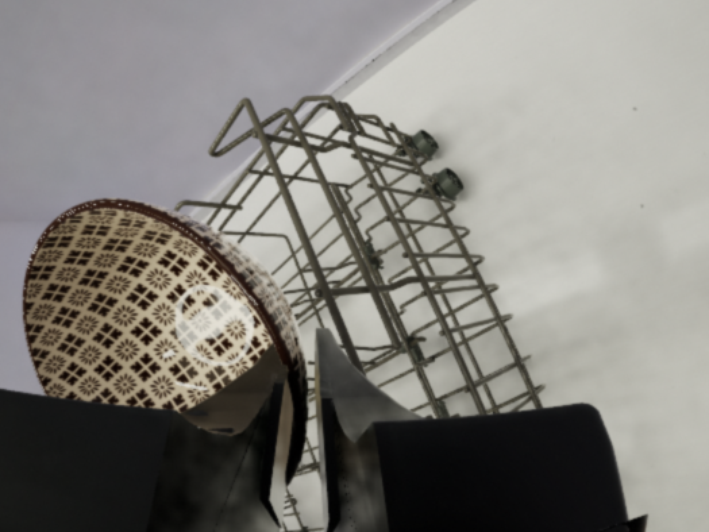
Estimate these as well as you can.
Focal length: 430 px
How far do I shift left or right to line up with the grey metal dish rack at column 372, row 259? Answer: Maybe 2.7 inches to the right.
